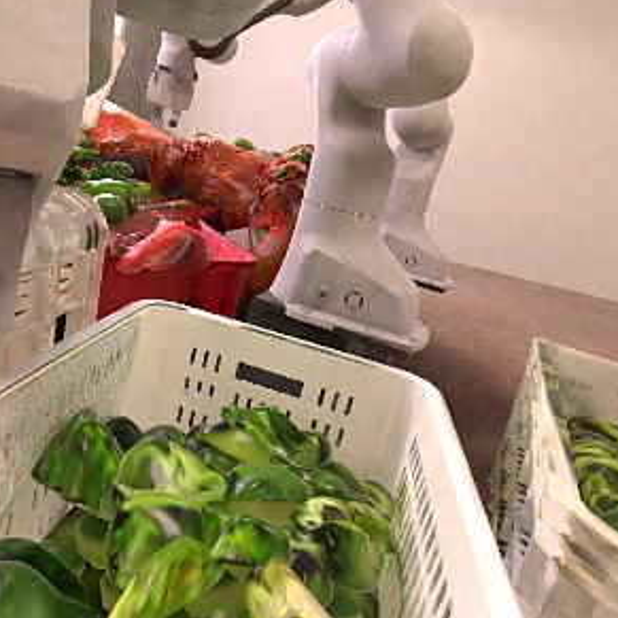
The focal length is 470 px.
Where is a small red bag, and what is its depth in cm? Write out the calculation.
Pixel: (143, 258)
Endpoints: (108, 248), (208, 248)
Apparent span = 208 - 108 = 100 px
Actual span ~ 16.2 cm
Distance = focal length * actual span / apparent span = 470 * 16.2 / 100 = 76.1 cm
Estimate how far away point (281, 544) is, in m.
0.323
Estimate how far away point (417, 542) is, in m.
0.390
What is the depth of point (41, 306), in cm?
51.3
